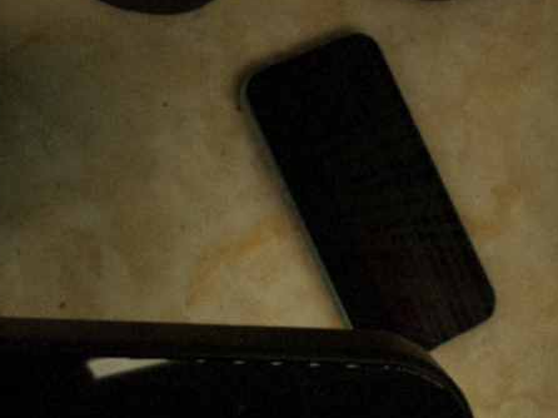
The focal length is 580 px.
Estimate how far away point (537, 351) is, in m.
0.277
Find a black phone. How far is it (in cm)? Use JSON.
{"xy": [397, 238], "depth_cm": 26.3}
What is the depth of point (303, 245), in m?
0.268
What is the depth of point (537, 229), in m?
0.285
